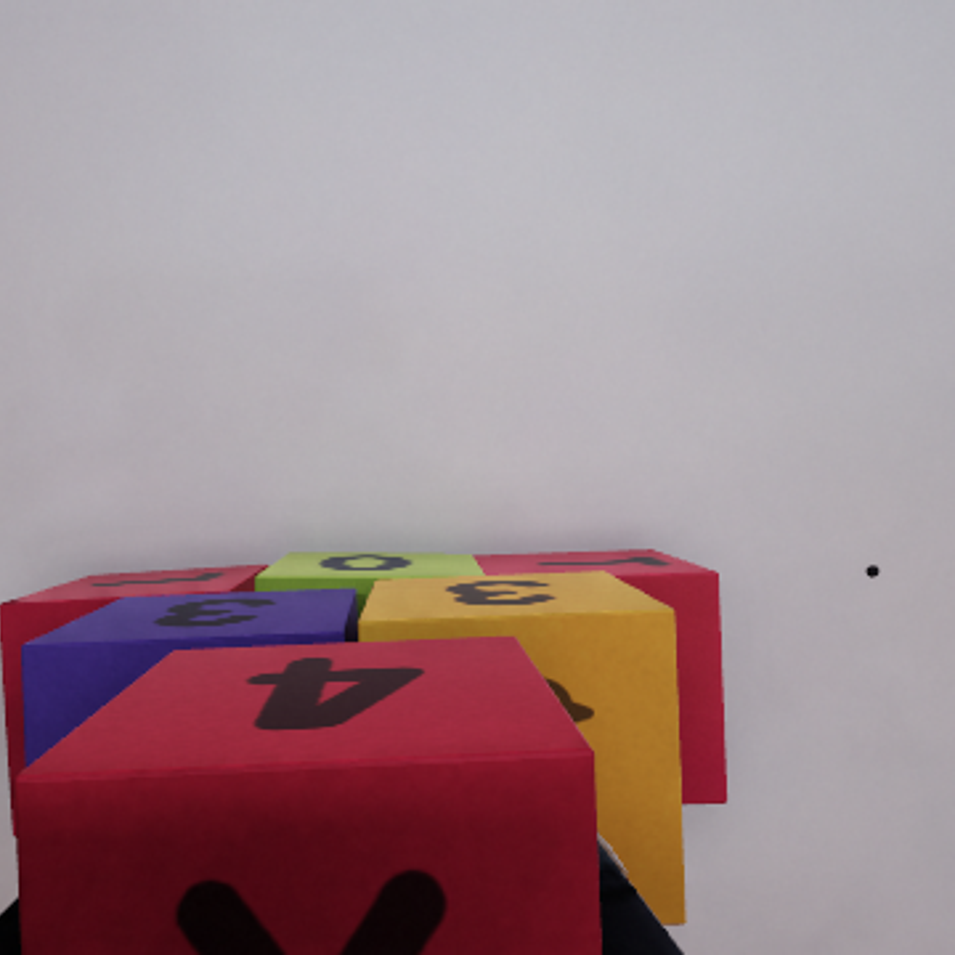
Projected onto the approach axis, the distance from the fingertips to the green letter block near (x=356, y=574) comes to 8.0 centimetres.
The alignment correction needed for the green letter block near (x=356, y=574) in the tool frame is 0.1 centimetres to the left and 1.4 centimetres down.
